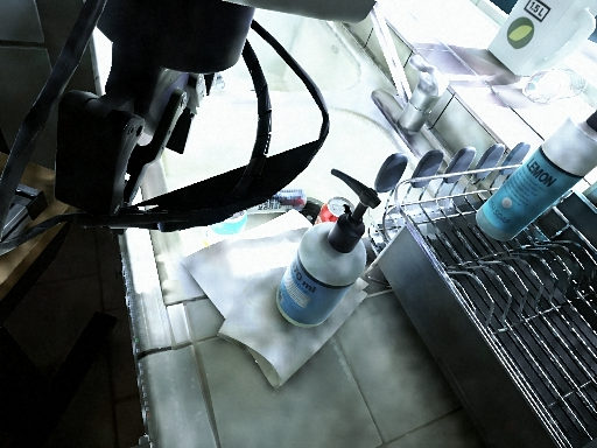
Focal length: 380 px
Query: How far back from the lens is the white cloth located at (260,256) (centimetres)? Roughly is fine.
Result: 47 cm
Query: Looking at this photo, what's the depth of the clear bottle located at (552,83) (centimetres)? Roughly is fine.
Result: 73 cm
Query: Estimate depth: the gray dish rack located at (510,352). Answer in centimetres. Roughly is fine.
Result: 46 cm
